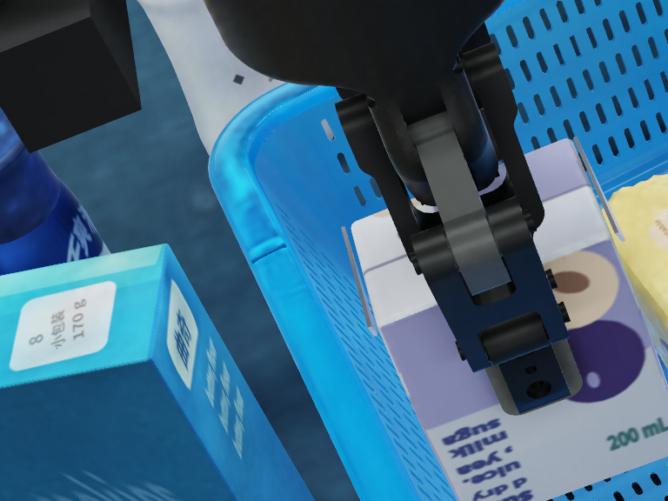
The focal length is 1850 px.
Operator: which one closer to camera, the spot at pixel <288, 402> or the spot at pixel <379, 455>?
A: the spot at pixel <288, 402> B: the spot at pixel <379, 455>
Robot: B
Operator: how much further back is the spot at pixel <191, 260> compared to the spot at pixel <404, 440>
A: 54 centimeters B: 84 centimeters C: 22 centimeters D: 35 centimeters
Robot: C
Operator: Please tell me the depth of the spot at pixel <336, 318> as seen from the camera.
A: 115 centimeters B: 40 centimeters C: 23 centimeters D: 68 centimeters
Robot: D
